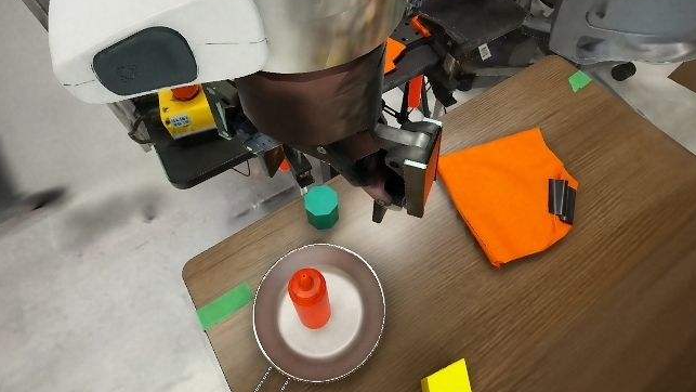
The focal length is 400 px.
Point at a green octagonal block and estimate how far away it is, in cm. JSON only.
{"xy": [319, 198], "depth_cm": 45.2}
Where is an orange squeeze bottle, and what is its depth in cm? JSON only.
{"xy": [312, 315], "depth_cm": 37.0}
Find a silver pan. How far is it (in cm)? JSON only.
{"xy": [306, 352], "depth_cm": 40.2}
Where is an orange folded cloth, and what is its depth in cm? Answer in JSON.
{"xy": [515, 173], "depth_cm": 49.3}
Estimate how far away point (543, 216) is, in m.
0.46
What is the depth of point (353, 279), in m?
0.44
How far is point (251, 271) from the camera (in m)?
0.45
